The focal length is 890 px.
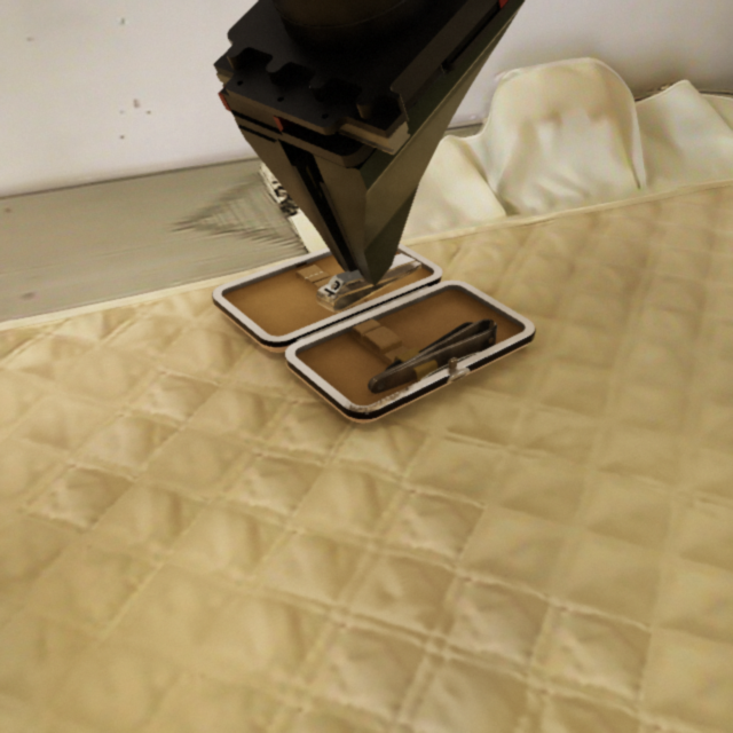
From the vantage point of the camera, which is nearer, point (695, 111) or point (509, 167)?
point (509, 167)

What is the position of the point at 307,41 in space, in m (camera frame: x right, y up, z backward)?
(-0.019, 0.104, -0.286)

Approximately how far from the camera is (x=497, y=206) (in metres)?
0.544

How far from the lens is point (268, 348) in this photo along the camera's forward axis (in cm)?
40.0

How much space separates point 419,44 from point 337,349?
15.8 cm

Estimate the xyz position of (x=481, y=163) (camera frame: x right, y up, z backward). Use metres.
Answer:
(0.074, 0.130, -0.569)

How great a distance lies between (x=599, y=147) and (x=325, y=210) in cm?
29.3

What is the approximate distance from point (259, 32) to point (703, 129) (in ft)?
1.384

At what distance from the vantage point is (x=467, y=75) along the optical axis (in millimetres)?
315

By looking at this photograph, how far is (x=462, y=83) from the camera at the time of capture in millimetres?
315

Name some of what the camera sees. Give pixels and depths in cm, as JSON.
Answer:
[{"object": "small silver nail clipper", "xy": [341, 294], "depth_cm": 35.3}]

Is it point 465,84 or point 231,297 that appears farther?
point 231,297

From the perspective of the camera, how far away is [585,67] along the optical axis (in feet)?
1.982

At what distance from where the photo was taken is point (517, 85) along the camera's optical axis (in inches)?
23.20

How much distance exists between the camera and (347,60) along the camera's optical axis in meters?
0.281

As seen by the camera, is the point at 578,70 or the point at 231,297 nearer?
the point at 231,297

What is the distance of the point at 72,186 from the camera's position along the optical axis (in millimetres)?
574

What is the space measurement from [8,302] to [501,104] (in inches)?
12.87
